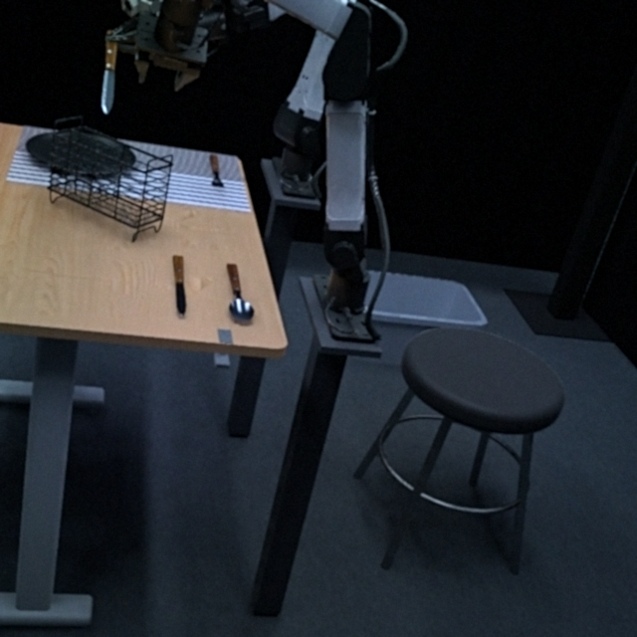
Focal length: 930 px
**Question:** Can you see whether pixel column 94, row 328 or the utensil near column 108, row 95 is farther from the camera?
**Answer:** utensil near column 108, row 95

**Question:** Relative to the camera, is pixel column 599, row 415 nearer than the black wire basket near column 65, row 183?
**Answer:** No

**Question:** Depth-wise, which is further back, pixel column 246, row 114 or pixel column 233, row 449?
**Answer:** pixel column 246, row 114

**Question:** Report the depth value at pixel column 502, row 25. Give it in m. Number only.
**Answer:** 2.79

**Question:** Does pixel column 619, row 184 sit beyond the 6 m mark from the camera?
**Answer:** No

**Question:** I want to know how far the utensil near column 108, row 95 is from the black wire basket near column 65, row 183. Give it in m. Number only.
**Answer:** 0.18

